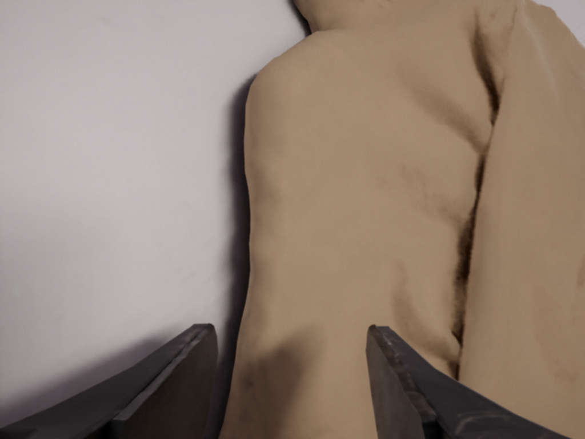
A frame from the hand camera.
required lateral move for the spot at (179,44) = left
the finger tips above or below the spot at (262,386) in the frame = above
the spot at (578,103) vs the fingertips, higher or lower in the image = higher
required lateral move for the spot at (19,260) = left
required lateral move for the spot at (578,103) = right
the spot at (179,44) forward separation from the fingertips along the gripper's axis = 8.4 cm
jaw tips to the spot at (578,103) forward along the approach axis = 15.7 cm
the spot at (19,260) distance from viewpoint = 13.4 cm
